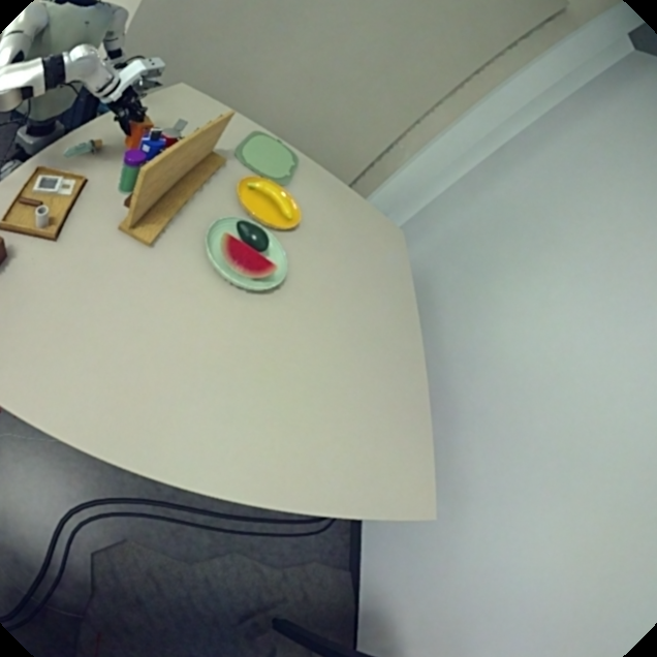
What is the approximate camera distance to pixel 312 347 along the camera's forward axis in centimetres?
64.2

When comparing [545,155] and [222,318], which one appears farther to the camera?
[545,155]

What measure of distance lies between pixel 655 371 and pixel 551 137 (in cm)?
135.7

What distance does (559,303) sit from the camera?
918mm

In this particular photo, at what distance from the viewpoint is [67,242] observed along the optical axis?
37.3cm

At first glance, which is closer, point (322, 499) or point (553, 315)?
point (322, 499)

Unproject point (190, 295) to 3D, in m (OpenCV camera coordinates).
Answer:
(-0.247, -0.058, 0.505)

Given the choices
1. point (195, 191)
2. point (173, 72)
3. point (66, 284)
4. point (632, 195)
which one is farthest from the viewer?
point (173, 72)

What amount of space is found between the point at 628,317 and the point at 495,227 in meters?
0.83

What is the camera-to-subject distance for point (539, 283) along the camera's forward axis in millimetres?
1020

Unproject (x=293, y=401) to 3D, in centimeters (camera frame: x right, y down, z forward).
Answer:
(-6.4, 13.4, 54.7)

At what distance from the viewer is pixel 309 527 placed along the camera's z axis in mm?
1143

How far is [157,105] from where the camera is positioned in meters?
0.67

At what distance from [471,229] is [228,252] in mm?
1373

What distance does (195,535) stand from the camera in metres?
0.85

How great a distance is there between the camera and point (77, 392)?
0.31 meters

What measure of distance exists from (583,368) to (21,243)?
1466mm
